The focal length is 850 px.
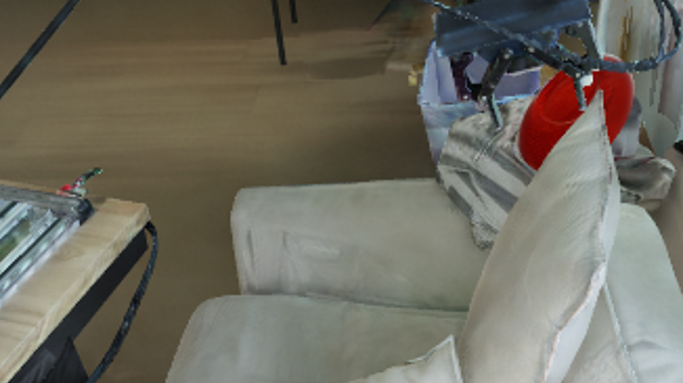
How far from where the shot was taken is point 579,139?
108.1cm

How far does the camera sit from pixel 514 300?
1.048 metres

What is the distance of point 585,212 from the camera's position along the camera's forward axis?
974 millimetres

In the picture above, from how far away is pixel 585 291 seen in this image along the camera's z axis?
877 millimetres

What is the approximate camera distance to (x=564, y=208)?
1.009 metres

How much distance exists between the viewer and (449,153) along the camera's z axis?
152.8 cm

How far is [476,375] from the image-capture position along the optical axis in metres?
1.124

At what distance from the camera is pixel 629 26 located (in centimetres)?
206.3

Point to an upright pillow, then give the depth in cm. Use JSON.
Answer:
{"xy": [520, 371], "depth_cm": 103.0}
